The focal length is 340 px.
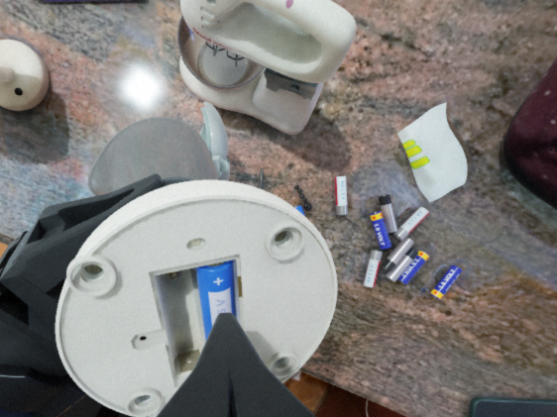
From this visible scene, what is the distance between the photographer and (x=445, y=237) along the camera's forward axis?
0.500 metres

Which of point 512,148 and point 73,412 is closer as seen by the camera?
point 512,148

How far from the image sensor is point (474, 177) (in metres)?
0.506

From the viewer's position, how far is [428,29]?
0.492 metres

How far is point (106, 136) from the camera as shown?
16.35 inches

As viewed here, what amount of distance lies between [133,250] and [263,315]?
58 millimetres

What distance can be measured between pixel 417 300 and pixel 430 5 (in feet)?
1.242

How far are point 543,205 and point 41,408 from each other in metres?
0.613

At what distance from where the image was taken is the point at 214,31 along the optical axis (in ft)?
0.988

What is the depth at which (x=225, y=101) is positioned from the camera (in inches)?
16.95

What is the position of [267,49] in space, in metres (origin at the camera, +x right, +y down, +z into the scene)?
(-0.016, -0.133, 0.310)

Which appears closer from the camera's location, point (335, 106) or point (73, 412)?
point (335, 106)

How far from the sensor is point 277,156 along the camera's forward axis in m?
0.456

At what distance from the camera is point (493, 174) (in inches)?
20.10

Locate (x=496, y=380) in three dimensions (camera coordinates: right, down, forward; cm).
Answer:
(30.0, 25.1, 51.7)

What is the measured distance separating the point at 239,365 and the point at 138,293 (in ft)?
0.181
